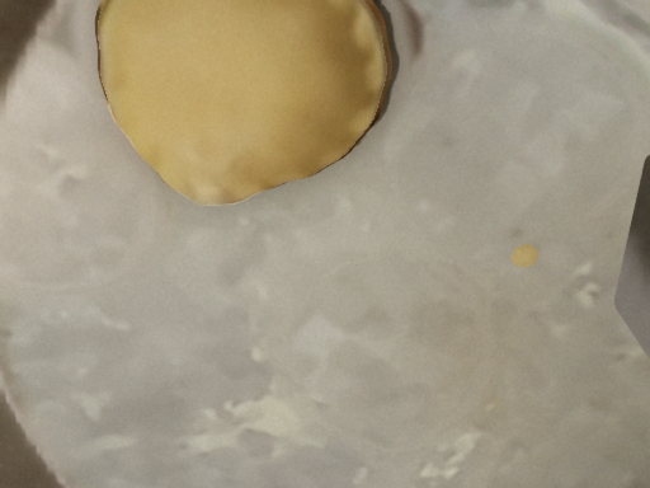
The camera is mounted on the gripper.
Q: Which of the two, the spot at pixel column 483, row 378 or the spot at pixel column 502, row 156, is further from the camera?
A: the spot at pixel column 483, row 378
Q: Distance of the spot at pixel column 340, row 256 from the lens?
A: 169 mm
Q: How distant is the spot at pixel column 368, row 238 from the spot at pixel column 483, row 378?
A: 51 mm
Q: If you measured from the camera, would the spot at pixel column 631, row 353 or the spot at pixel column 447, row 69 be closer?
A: the spot at pixel column 447, row 69
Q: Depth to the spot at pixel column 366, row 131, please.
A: 154 mm
